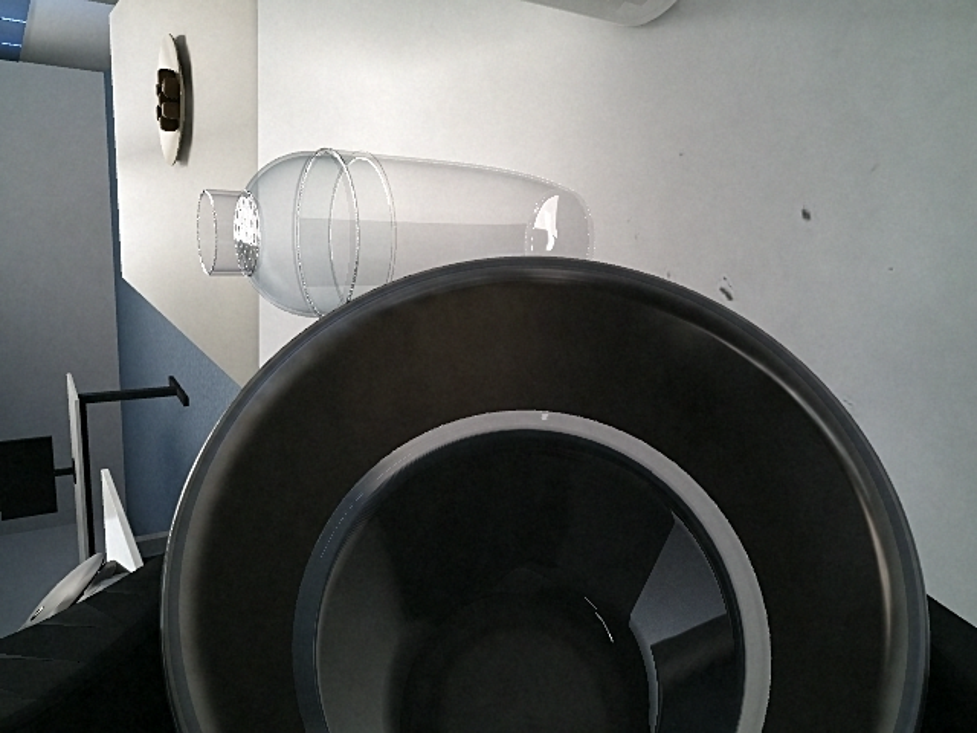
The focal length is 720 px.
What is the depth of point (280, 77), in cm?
87.3
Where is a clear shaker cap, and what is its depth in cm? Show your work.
Location: (275, 232)
Opposite edges: (269, 162), (288, 312)
Span in pixels = √((288 - 269)² + (312 - 162)²) = 151 px
Actual span ≈ 7.1 cm
Depth = focal length · actual span / span in pixels = 720 · 7.1 / 151 = 33.9 cm
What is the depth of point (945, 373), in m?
0.269
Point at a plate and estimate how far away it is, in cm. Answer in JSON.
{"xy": [167, 46], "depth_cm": 136.1}
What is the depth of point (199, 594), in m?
0.085
